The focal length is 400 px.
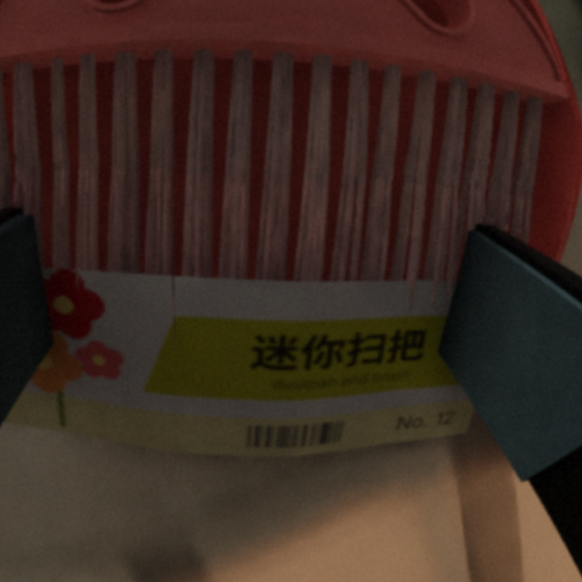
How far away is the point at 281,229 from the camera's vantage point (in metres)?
0.072

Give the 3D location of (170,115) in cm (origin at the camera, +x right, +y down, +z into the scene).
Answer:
(-2.0, -2.9, 6.0)

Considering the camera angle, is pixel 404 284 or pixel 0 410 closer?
pixel 0 410

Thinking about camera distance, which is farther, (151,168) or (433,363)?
(433,363)

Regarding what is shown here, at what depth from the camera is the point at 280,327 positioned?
7.5 cm

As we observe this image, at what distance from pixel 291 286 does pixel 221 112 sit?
3.7cm

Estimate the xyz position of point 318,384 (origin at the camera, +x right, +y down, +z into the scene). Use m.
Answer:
(0.006, 0.019, 0.081)

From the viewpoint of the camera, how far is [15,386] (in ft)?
0.186

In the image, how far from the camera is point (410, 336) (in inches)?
3.28

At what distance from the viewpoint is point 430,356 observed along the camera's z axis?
8.6 cm

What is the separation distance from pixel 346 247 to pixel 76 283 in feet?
0.171

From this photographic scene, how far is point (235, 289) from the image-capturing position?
0.072 meters

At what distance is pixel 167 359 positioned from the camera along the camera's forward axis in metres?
0.075

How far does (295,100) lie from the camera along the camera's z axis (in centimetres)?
7.6

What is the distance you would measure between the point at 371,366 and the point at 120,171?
0.206 ft

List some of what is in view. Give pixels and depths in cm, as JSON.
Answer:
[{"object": "coral red brush", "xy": [334, 9], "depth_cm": 5.3}, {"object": "paper label card", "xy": [272, 360], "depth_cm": 7.7}]
